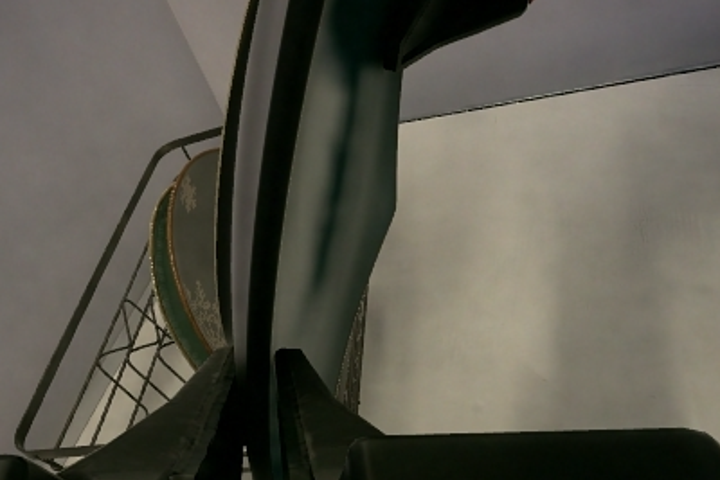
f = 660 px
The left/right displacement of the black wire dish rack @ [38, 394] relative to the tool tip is 0.179 m left.
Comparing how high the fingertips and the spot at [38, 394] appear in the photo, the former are higher.
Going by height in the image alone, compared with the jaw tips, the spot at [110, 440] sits lower.
